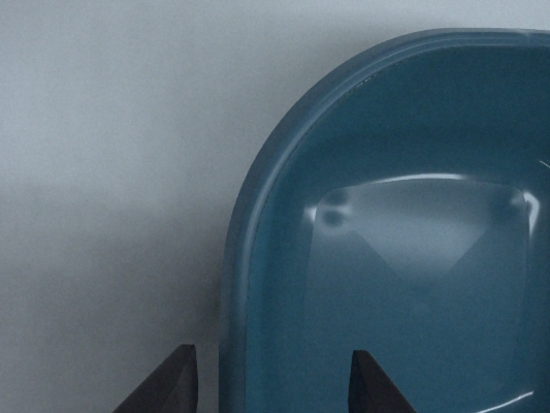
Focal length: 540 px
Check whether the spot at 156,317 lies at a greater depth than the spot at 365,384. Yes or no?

yes

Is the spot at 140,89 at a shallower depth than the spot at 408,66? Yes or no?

no

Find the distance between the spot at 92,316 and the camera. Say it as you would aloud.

one hundred fifty-two millimetres

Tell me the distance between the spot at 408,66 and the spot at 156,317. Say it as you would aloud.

one hundred one millimetres

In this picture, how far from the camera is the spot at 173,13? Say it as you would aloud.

one hundred forty-four millimetres

